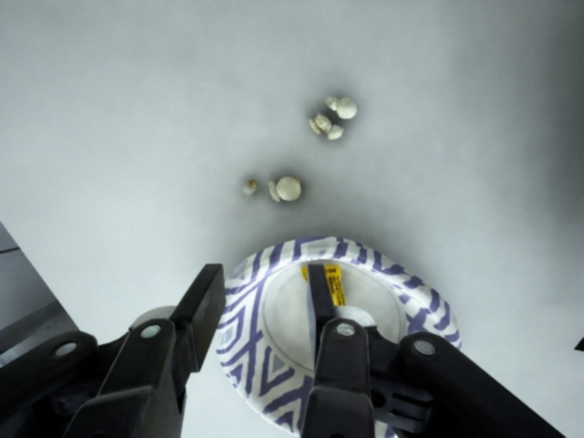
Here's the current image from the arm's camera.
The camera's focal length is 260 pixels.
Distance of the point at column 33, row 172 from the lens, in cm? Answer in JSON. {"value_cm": 21.2}
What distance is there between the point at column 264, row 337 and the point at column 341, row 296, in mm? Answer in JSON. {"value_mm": 75}
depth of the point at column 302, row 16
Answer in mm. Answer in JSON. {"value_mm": 143}
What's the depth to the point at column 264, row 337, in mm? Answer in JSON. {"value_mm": 202}
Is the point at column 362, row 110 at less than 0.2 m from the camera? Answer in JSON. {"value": true}
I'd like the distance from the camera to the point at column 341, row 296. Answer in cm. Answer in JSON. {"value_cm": 17.1}
